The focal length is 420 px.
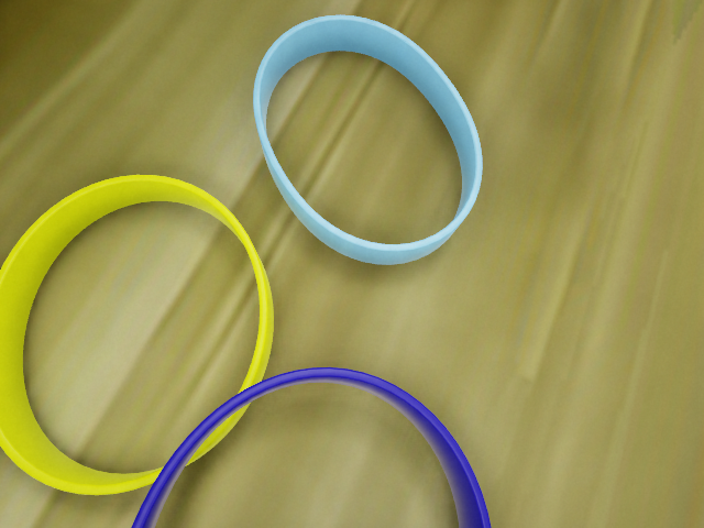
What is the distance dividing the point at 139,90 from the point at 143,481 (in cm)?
10.2

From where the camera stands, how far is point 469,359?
106 millimetres

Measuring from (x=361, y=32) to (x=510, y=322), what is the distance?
0.300ft

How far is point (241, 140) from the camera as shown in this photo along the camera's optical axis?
0.391 feet

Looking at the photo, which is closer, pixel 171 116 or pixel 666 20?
pixel 171 116

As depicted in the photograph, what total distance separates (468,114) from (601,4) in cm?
7.7

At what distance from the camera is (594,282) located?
4.46 inches

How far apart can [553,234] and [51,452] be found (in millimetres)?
132

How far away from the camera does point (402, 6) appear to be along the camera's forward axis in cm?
13.6

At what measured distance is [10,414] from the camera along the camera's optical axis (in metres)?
0.089

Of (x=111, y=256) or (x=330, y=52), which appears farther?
(x=330, y=52)

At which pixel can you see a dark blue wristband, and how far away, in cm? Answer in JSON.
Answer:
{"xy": [462, 488], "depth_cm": 8.4}

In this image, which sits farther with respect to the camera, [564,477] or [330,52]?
[330,52]

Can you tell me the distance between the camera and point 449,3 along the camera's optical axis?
0.452 ft

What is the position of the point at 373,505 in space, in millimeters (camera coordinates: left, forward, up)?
(-5, 95, -54)

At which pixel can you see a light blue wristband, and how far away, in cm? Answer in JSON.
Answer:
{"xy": [323, 33], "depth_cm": 12.2}

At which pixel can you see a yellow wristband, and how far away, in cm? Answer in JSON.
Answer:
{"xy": [61, 228], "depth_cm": 10.2}

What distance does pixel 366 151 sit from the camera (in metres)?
0.121

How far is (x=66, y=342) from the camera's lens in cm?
10.1

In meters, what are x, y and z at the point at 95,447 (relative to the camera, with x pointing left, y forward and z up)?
(0.058, 0.095, -0.041)
